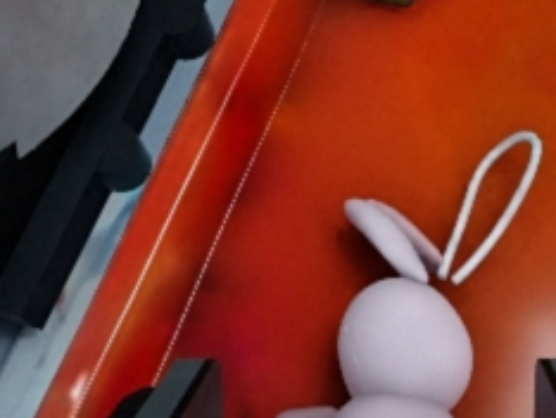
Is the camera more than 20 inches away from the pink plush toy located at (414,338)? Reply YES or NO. NO.
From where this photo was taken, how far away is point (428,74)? The distance between the lens and point (428,74) is 10.2 inches.
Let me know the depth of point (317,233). The distance between the camera and point (317,233) comes out to 9.8 inches.
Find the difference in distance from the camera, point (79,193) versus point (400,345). Compared with point (400,345), point (79,193) is farther from the lens by 2.1 inches.
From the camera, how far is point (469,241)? The range from the camera to point (469,241) is 9.5 inches.
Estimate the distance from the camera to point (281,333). The distance between the lens and point (281,333) is 9.4 inches.
